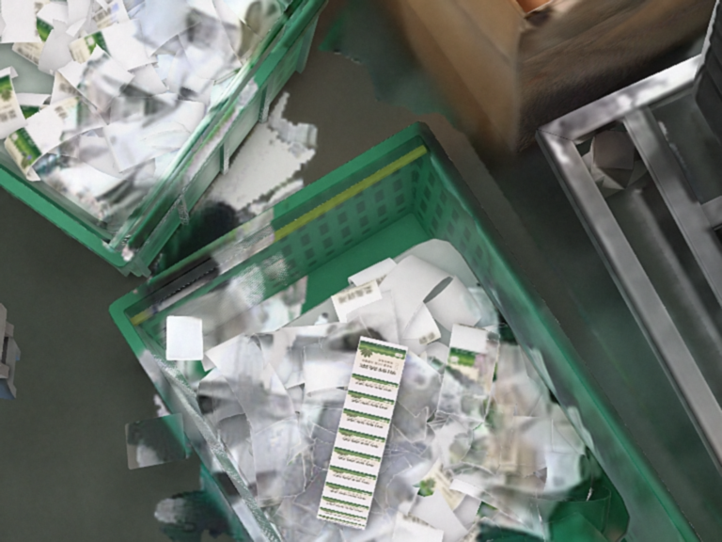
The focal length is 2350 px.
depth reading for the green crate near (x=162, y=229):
2.64 m.
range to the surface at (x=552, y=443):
2.51 m.
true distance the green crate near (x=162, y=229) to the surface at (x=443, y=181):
0.33 m.
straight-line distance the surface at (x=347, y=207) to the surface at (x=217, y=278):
0.17 m.
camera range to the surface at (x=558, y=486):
2.49 m.
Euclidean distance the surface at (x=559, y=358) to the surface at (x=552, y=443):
0.09 m.
